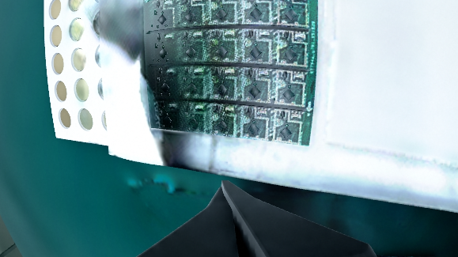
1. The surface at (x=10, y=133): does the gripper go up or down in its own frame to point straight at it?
For pointing at the surface at (x=10, y=133), the required vertical shift in gripper coordinates is down.
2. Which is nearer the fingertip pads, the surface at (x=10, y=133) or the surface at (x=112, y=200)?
The surface at (x=112, y=200) is closer.
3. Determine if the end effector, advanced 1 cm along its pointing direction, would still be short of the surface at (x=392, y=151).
yes
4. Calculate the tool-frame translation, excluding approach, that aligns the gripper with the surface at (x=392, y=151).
The move is 10.8 cm right and 1.1 cm up.
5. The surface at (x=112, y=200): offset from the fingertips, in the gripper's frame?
The hand-frame displacement from the fingertips to the surface at (x=112, y=200) is 11.4 cm left, 9.7 cm down and 13.0 cm forward.
